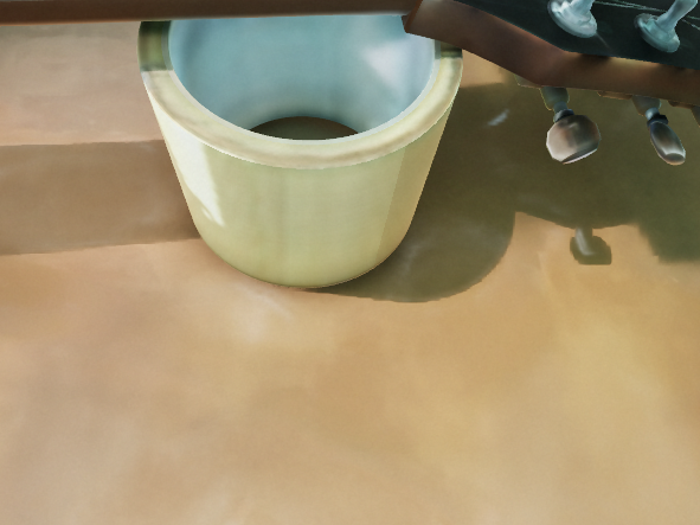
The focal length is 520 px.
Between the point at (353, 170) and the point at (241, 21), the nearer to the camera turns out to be the point at (353, 170).
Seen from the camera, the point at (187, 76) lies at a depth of 168 millimetres.
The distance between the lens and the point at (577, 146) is 151 millimetres.
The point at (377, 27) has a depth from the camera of 181 millimetres.
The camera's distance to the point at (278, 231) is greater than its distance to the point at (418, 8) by 21 millimetres.
